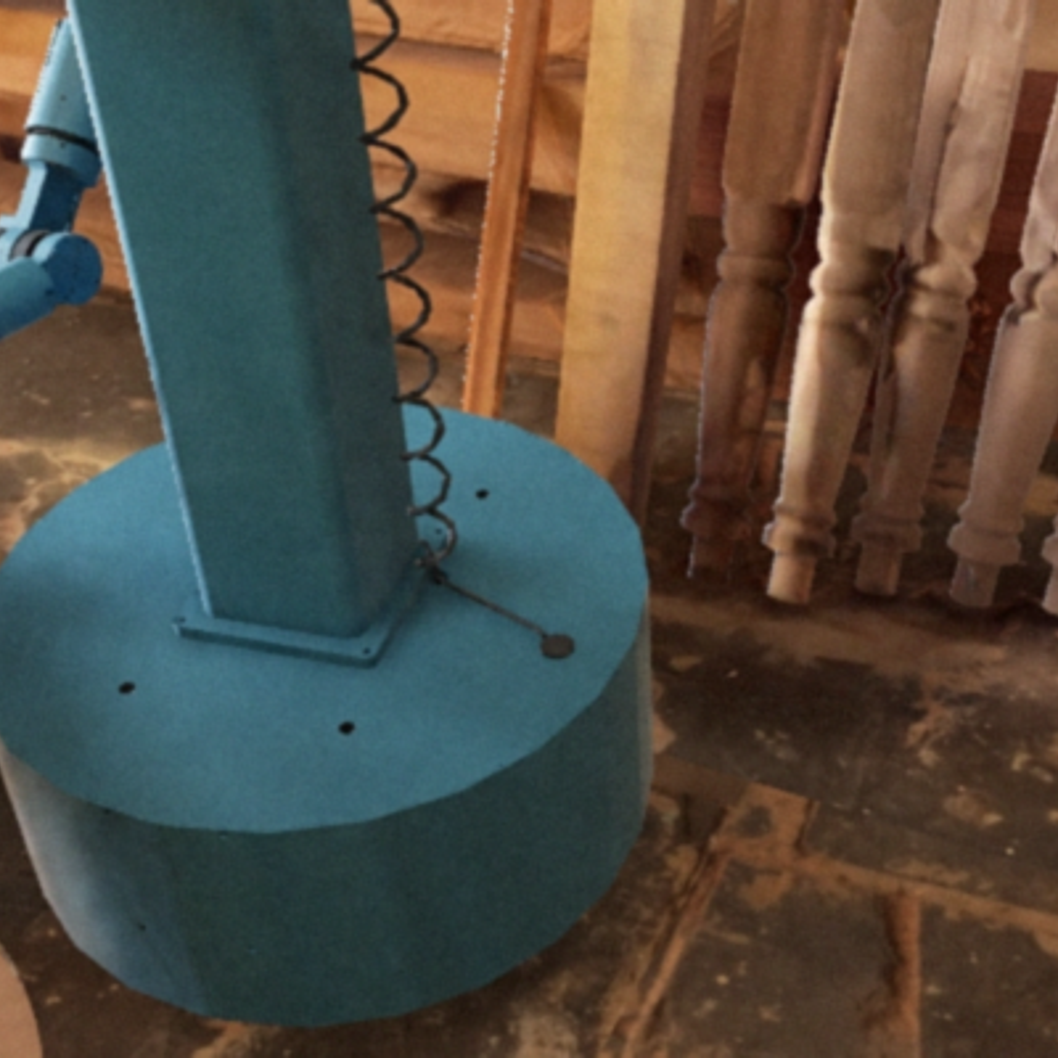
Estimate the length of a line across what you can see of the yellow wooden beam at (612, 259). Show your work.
Physical size ≈ 12.0 cm
Edges: (571, 254), (679, 268)
Size in pixels = √((679 − 571)² + (268 − 254)²) = 109 px
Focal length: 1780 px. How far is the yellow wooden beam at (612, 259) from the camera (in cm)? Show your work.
Distance = focal length × physical size / size in pixels = 1780 × 12.0 / 109 = 196.0 cm
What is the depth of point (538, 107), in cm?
193.5
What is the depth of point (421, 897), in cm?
135.5
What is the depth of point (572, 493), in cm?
159.6
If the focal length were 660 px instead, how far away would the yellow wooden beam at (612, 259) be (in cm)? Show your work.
Distance = focal length × physical size / size in pixels = 660 × 12.0 / 109 = 72.7 cm
